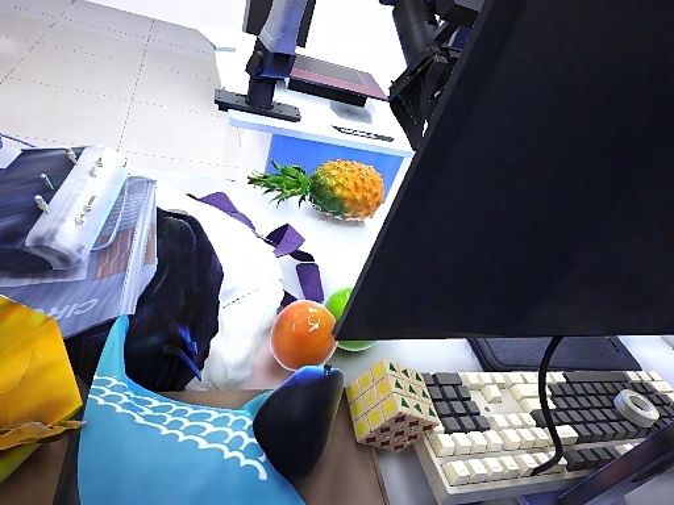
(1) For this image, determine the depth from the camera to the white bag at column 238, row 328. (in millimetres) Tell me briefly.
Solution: Roughly 414 millimetres from the viewpoint.
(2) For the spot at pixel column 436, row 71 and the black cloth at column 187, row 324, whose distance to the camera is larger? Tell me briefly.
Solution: That would be the spot at pixel column 436, row 71.
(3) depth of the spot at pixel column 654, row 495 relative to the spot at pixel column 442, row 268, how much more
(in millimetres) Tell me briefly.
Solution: 231 millimetres more distance.
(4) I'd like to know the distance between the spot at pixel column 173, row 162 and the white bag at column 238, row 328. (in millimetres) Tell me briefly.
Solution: I get 1884 millimetres.
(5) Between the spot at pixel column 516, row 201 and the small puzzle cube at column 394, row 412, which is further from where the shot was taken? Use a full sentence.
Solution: The small puzzle cube at column 394, row 412 is further away.
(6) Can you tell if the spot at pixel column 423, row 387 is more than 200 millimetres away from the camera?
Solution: yes
